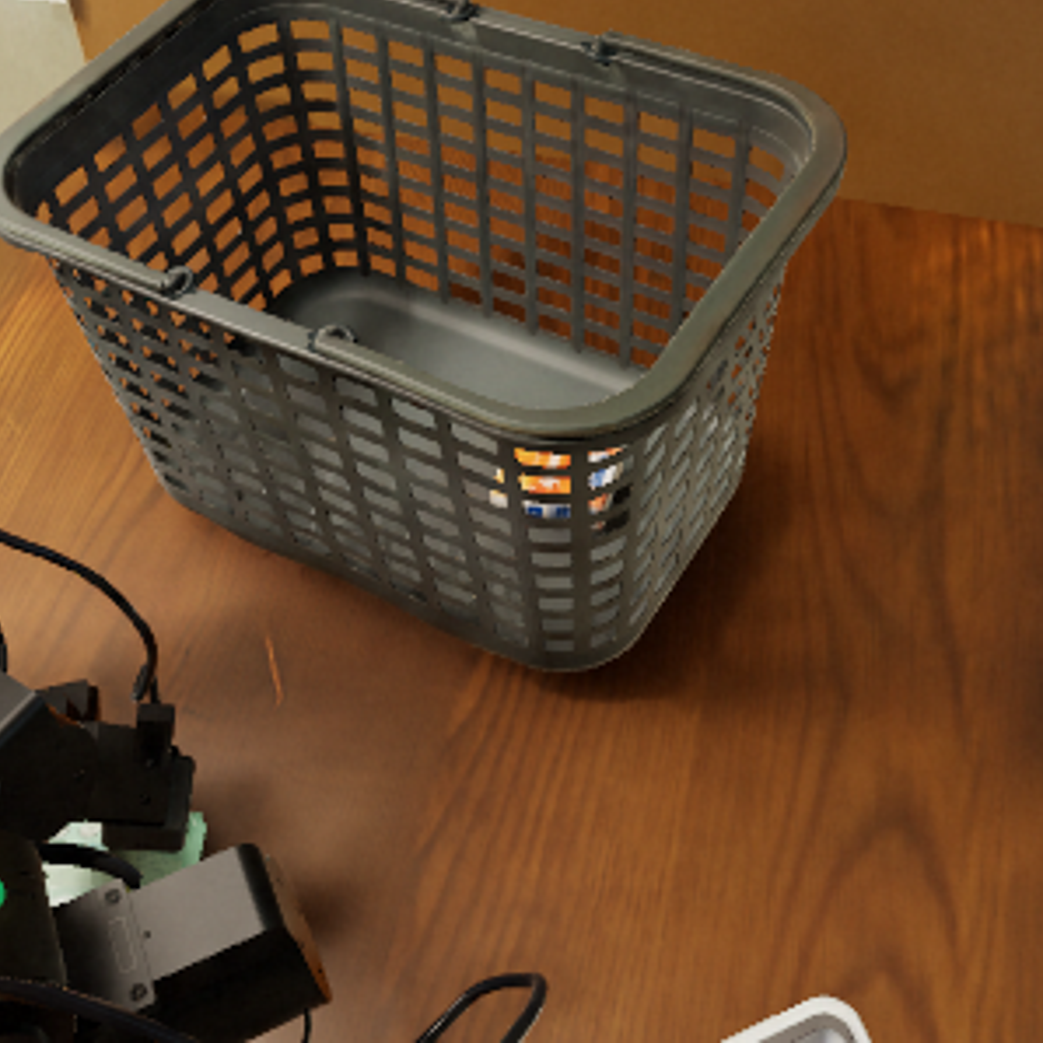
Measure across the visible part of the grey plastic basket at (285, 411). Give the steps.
Real size ≈ 35.9 cm
Edges: (279, 556), (468, 0)
Size in the image = √((468 - 279)² + (556 - 0)²) = 587 px
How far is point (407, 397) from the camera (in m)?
0.80
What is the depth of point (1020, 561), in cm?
102.7
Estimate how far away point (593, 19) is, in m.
1.26
